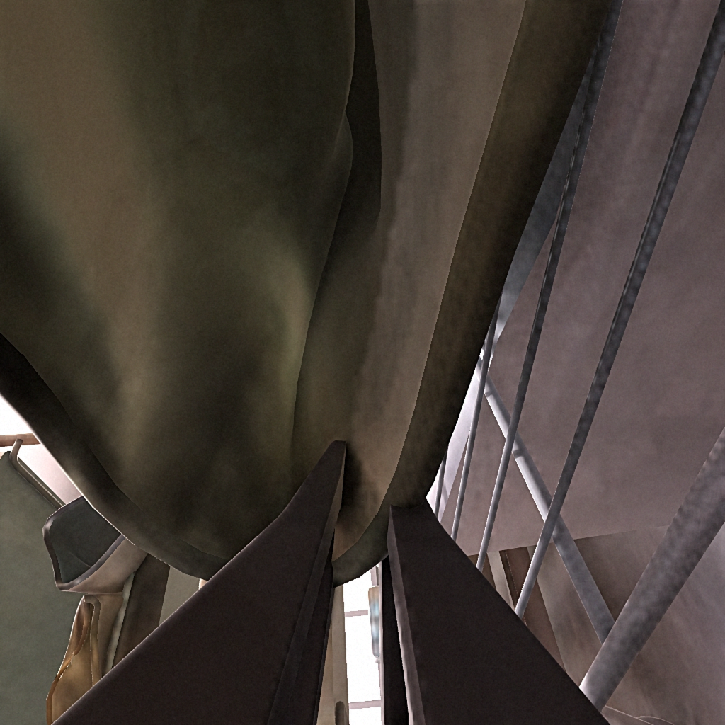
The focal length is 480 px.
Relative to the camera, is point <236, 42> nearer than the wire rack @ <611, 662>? No.
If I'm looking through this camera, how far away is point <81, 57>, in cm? Around 9.6 centimetres.
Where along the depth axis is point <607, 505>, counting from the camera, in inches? Around 10.1 inches.
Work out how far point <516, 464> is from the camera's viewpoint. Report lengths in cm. Around 20.6 centimetres.
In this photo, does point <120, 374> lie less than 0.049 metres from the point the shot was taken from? No.
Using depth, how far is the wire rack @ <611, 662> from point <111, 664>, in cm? Around 57.7 centimetres.
